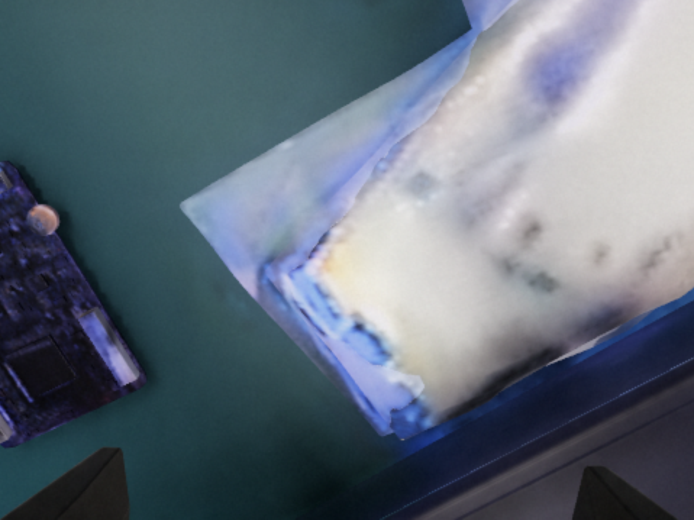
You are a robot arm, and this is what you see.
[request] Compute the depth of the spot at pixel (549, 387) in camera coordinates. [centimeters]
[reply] Looks like 17.5 cm.
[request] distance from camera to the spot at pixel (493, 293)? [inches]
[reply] The camera is 6.5 in from the spot at pixel (493, 293).
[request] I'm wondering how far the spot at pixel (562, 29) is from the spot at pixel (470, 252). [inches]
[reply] Roughly 1.9 in in a straight line.
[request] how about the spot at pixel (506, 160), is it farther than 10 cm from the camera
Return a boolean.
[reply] True
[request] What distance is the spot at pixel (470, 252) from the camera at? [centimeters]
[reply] Close to 16.1 cm.
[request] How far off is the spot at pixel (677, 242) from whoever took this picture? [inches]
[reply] Close to 6.3 in.
